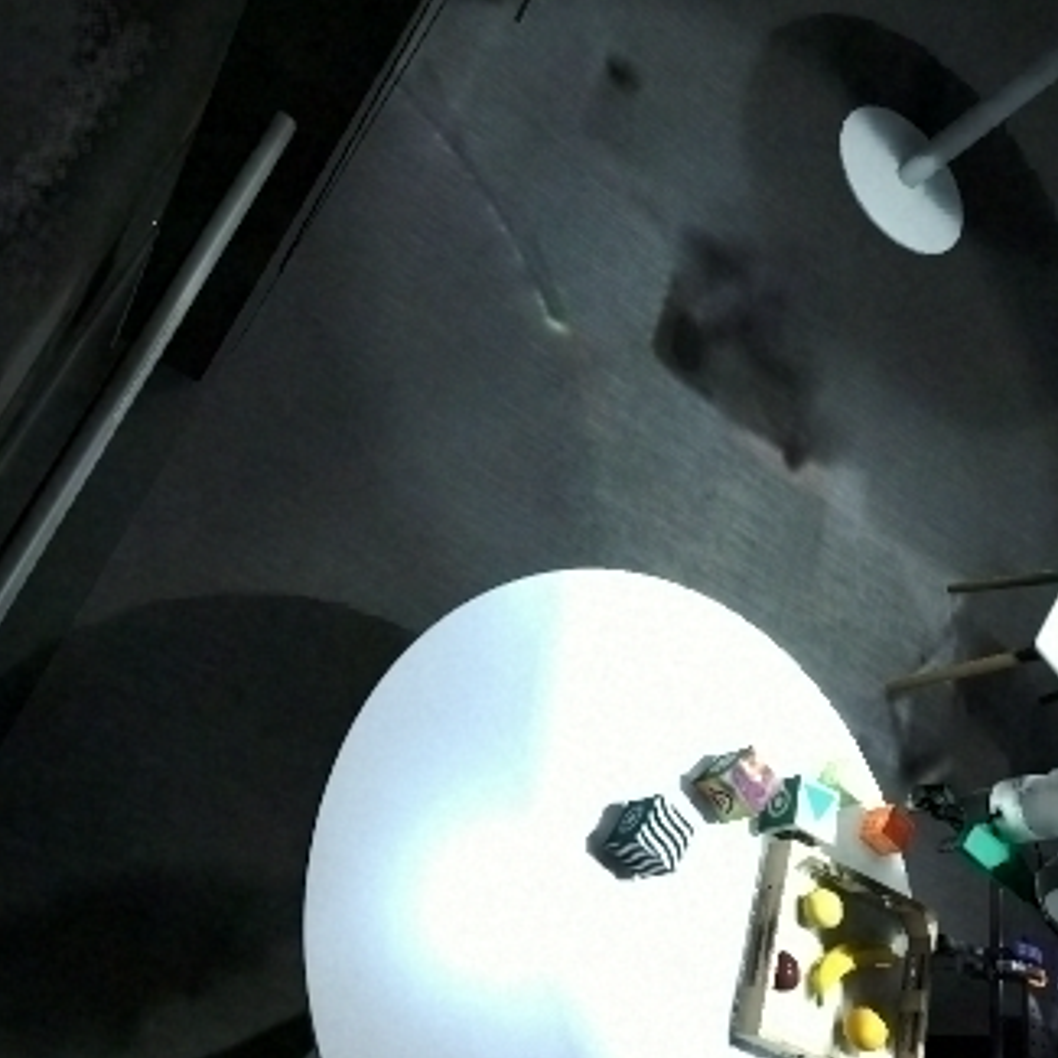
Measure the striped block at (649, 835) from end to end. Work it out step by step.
True span ≈ 10.6 cm
Opposite edges: (622, 810), (679, 862)
Span in the image = √((679 - 622)² + (862 - 810)²) = 77 px
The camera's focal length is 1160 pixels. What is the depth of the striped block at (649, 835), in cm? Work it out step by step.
Depth = focal length × true span / span in the image = 1160 × 10.6 / 77 = 159.7 cm
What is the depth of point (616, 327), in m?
2.93
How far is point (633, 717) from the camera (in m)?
1.68
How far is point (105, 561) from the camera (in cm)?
210.6
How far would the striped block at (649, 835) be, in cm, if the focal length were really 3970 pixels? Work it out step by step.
Depth = focal length × true span / span in the image = 3970 × 10.6 / 77 = 546.5 cm
